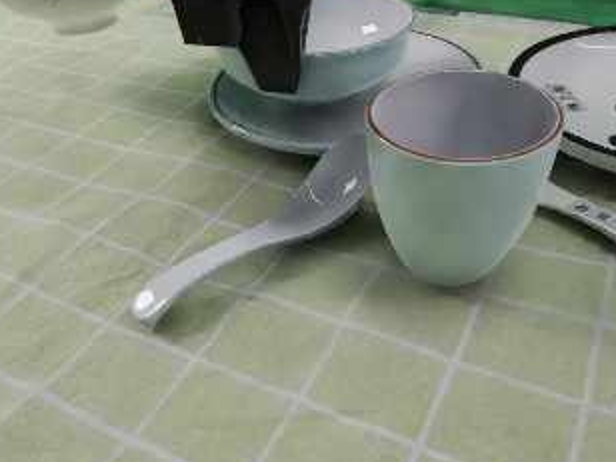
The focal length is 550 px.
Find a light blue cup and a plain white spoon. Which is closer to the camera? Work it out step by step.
Light blue cup: pixel (451, 211), depth: about 19.2 cm
Plain white spoon: pixel (345, 187), depth: about 28.3 cm
Compare the depths: 19.2 < 28.3
Answer: light blue cup
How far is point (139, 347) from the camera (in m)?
0.227
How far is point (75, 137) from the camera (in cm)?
36.3
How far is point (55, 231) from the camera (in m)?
0.279
